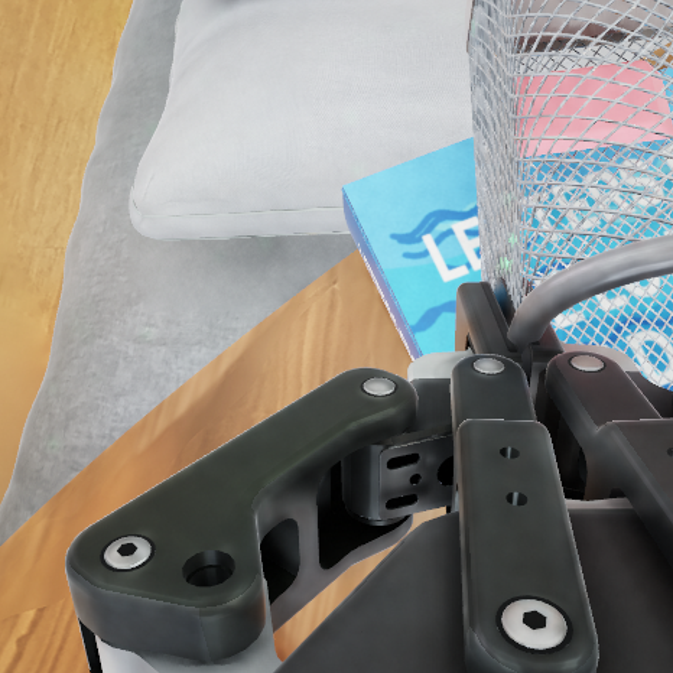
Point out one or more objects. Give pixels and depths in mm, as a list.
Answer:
- mesh pencil holder [509, 33]: 154 mm

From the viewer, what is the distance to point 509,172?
0.510ft

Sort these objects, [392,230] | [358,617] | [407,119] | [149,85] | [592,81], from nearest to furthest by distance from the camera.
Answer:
[358,617] < [592,81] < [392,230] < [407,119] < [149,85]

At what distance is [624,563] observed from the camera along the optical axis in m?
0.09

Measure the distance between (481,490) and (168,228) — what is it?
688 millimetres

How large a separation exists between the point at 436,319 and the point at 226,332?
578mm

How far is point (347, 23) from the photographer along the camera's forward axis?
0.74 meters

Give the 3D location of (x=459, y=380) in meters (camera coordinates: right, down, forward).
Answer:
(0.019, 0.007, 0.122)

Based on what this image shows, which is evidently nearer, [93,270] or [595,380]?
[595,380]

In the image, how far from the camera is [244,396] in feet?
0.93

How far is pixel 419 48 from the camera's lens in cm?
70.8

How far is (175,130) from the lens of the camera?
726 mm

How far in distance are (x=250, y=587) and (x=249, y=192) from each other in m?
0.65

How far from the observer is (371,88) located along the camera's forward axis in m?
0.69

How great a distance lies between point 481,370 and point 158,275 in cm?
76.0

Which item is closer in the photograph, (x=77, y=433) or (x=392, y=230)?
(x=392, y=230)

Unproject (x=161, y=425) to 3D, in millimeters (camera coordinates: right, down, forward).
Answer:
(-64, 32, 283)

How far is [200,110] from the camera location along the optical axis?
720 millimetres
